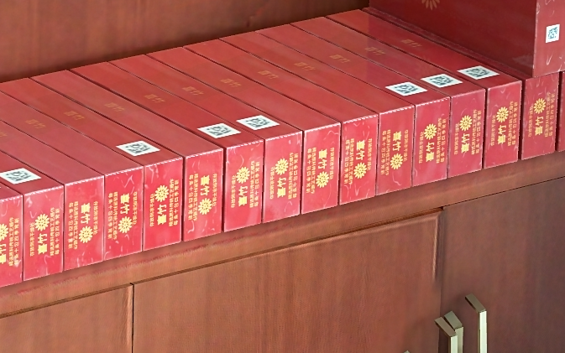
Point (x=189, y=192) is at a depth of 3.89 meters.
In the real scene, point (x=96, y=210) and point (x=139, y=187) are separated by 0.05 meters, point to point.
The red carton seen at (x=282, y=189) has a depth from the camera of 3.96 meters.
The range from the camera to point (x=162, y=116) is 3.99 meters.
